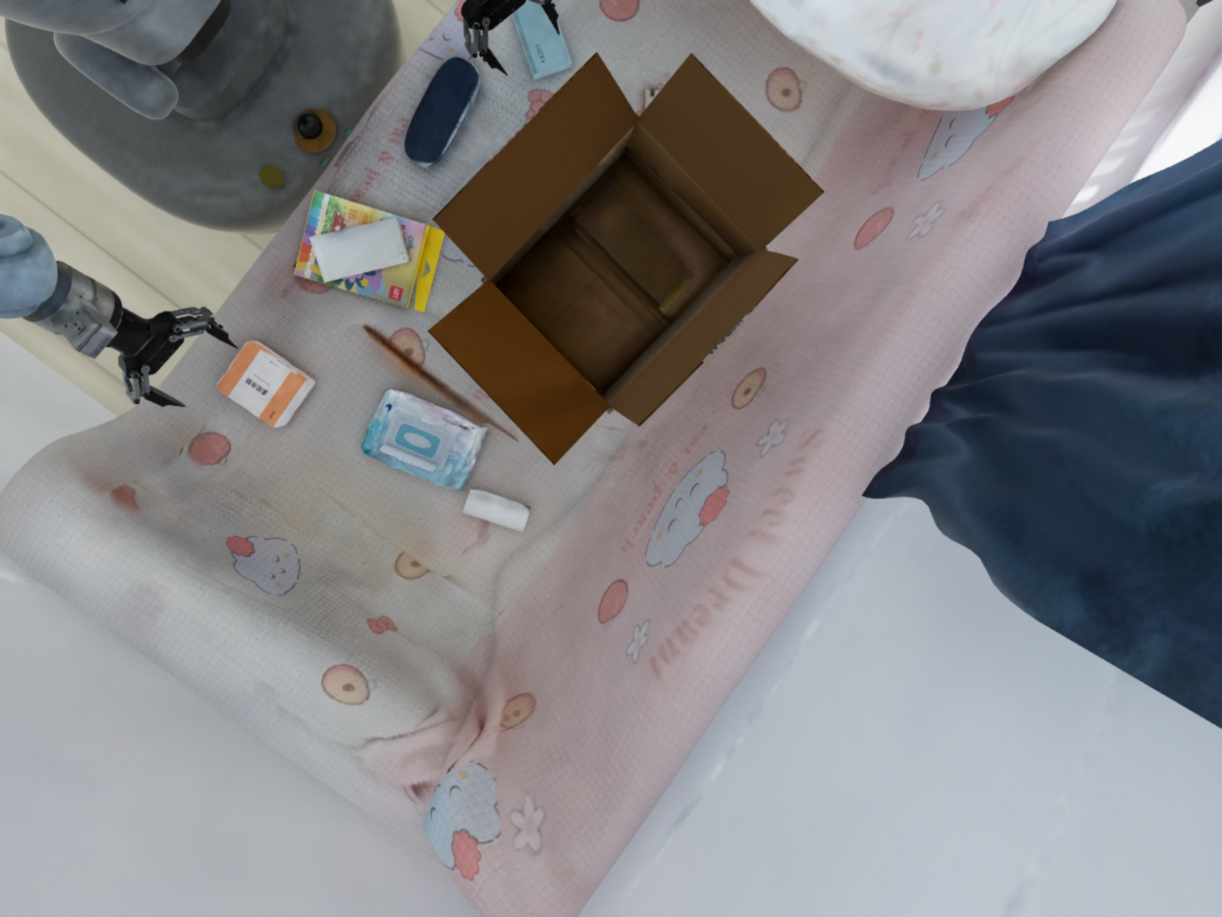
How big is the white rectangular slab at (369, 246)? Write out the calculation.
Actual size ≈ 13.3 cm
Edge pixels: (317, 259), (404, 238)
Size in pixels = √((404 - 317)² + (259 - 238)²) = 89 px
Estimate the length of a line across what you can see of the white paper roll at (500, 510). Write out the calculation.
Actual size ≈ 9.8 cm
Edge pixels: (466, 499), (526, 519)
Size in pixels = √((526 - 466)² + (519 - 499)²) = 63 px
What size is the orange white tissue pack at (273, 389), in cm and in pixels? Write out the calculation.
Actual size ≈ 11.0 cm
Edge pixels: (233, 361), (297, 406)
Size in pixels = √((297 - 233)² + (406 - 361)²) = 78 px
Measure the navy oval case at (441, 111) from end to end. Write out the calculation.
Actual size ≈ 16.3 cm
Edge pixels: (416, 163), (467, 61)
Size in pixels = √((467 - 416)² + (163 - 61)²) = 114 px
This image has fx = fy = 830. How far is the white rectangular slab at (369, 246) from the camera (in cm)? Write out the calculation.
Depth = focal length · actual size / size in pixels = 830 · 13.3 / 89 = 124.0 cm
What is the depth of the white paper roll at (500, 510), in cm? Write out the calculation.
Depth = focal length · actual size / size in pixels = 830 · 9.8 / 63 = 129.1 cm
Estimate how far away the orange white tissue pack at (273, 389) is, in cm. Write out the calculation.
Depth = focal length · actual size / size in pixels = 830 · 11.0 / 78 = 117.1 cm
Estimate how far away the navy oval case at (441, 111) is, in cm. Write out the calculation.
Depth = focal length · actual size / size in pixels = 830 · 16.3 / 114 = 118.7 cm
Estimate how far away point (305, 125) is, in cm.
133.1
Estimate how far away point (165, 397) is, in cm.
108.4
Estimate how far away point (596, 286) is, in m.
1.269
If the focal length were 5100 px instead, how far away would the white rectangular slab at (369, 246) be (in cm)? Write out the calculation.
Depth = focal length · actual size / size in pixels = 5100 · 13.3 / 89 = 762.1 cm
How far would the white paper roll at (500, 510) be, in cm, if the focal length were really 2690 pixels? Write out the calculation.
Depth = focal length · actual size / size in pixels = 2690 · 9.8 / 63 = 418.4 cm
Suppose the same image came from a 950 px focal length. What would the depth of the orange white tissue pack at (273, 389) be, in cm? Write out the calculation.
Depth = focal length · actual size / size in pixels = 950 · 11.0 / 78 = 134.0 cm
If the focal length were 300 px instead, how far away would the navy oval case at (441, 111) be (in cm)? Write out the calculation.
Depth = focal length · actual size / size in pixels = 300 · 16.3 / 114 = 42.9 cm
